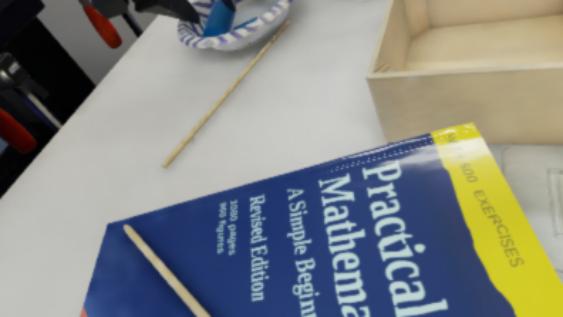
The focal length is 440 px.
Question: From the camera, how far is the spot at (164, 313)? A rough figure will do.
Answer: 24 cm

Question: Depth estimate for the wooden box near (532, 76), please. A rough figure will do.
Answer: 23 cm

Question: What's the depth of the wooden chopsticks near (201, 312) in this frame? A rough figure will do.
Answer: 22 cm

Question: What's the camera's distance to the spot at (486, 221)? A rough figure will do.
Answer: 20 cm

